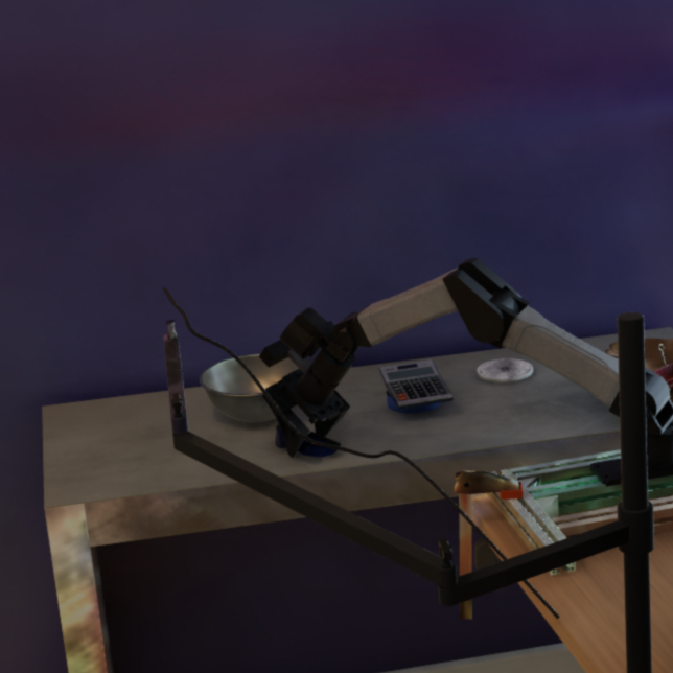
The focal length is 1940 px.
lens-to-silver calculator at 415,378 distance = 11.3 feet
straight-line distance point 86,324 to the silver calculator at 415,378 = 2.0 feet
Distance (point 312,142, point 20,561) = 3.2 feet
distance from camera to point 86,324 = 11.6 feet
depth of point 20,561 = 12.0 feet
